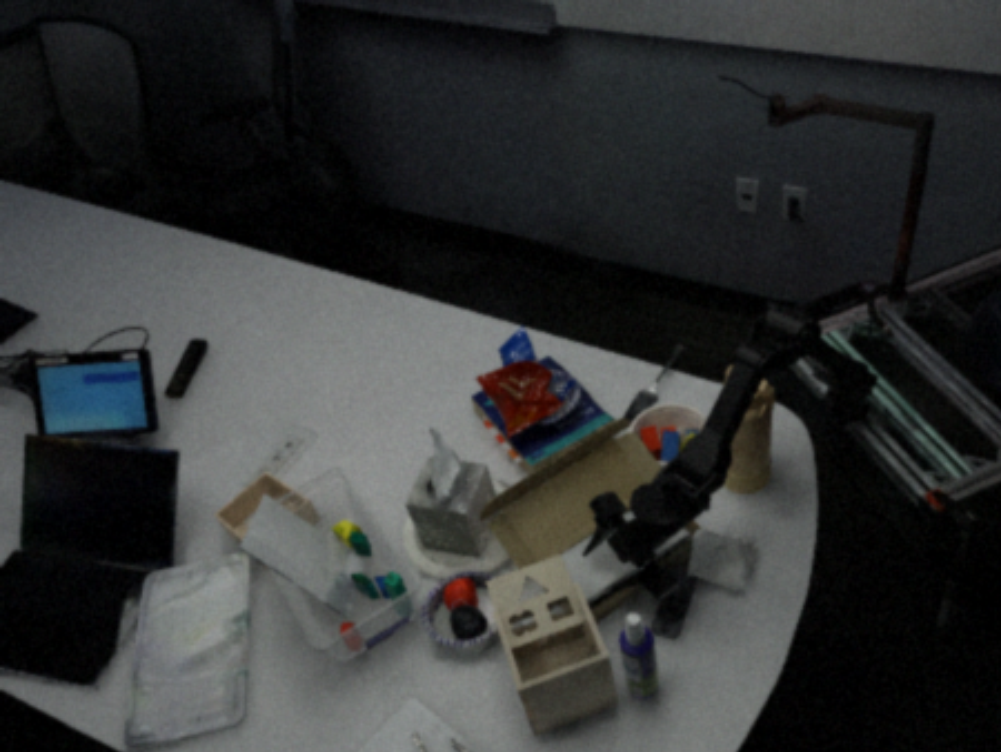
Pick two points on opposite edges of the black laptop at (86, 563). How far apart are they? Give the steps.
Real size ≈ 43.7 cm
Edge pixels: (65, 682), (109, 443)
Size in pixels = √((109 - 65)² + (682 - 443)²) = 243 px
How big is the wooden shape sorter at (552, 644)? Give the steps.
Real size ≈ 24.2 cm
Edge pixels: (525, 567), (579, 718)
Size in pixels = √((579 - 525)² + (718 - 567)²) = 160 px
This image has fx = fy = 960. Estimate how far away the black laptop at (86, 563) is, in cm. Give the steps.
Depth = focal length × real size / size in pixels = 960 × 43.7 / 243 = 172.6 cm
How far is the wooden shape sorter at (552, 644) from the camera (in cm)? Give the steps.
Depth = focal length × real size / size in pixels = 960 × 24.2 / 160 = 145.2 cm
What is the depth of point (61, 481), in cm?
182.2
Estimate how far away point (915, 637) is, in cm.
233.1
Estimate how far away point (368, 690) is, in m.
1.549
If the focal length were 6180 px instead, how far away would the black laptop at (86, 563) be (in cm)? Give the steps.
Depth = focal length × real size / size in pixels = 6180 × 43.7 / 243 = 1111.4 cm
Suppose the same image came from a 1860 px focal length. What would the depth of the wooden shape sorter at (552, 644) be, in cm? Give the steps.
Depth = focal length × real size / size in pixels = 1860 × 24.2 / 160 = 281.3 cm
